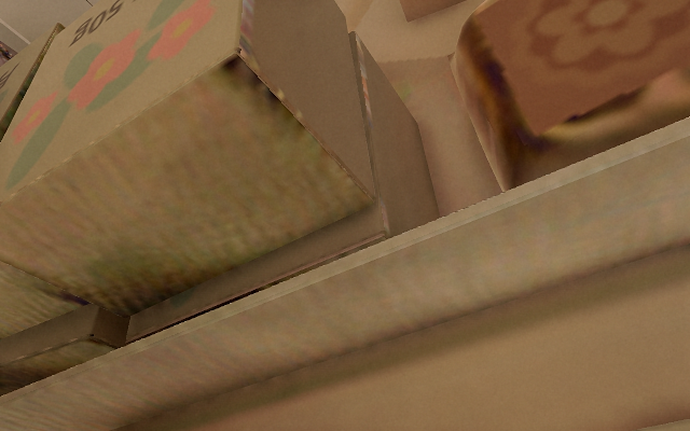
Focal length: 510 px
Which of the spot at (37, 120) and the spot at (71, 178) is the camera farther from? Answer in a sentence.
It would be the spot at (37, 120).

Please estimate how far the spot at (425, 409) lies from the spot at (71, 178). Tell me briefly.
Somewhere around 3.6 in.

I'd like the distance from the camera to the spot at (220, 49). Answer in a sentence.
The spot at (220, 49) sits about 3.7 in away.

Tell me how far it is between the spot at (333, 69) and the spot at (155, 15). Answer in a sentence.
The distance is about 1.8 in.

